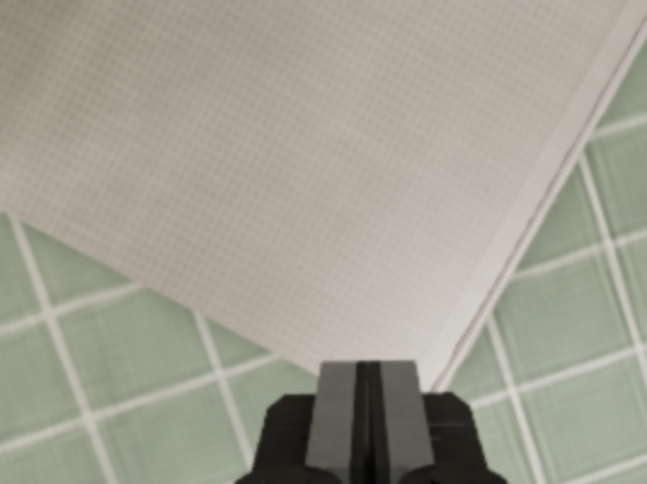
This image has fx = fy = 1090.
> How far apart are the point at (454, 361) and the point at (449, 185) in real space, point to point? I need it in centimeters. Round it.
6
> what depth is the point at (347, 286) at
I need it in centimeters. Round it.
37
> the camera and the point at (204, 335) less than 80 cm apart?
Yes
> Please report the distance between the lens and the point at (195, 238). I need it in centimeters. Round it.
37
> What's the depth of the point at (454, 361) in this frame? I need it in centimeters. Round it.
38
> Distance of the point at (514, 73) from the lens? I need it in centimeters. Round it.
37
> From this vantage point, how far off is the point at (56, 238)? I need it in centimeters. Round it.
37
> Let me know the depth of the point at (449, 185). I need it in centimeters. Round it.
37
